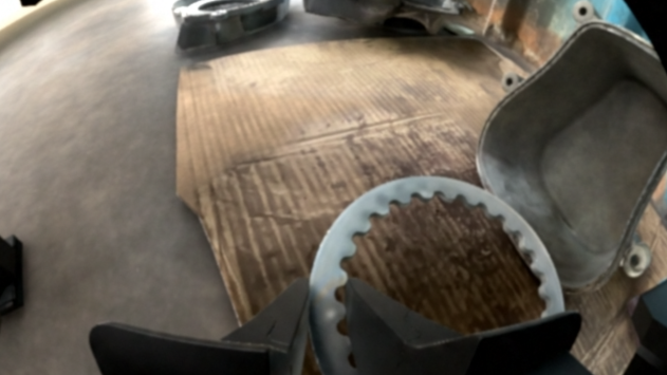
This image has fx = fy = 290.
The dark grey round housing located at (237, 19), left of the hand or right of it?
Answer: left
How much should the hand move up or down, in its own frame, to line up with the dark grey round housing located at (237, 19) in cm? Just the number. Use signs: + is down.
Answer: -21.9
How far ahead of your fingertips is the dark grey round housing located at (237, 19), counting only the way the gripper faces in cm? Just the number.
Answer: 27.2
